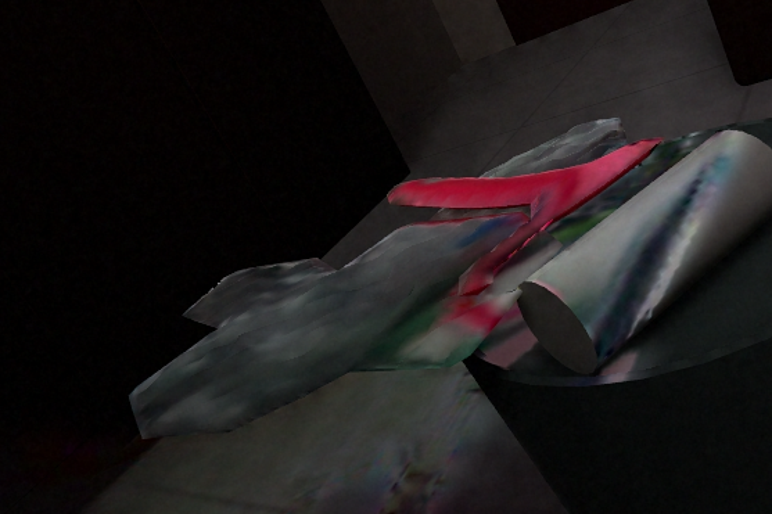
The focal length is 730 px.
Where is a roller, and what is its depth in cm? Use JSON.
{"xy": [575, 294], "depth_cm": 25.7}
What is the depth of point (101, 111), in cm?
129.8
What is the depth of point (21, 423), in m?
1.102
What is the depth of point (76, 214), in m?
1.228
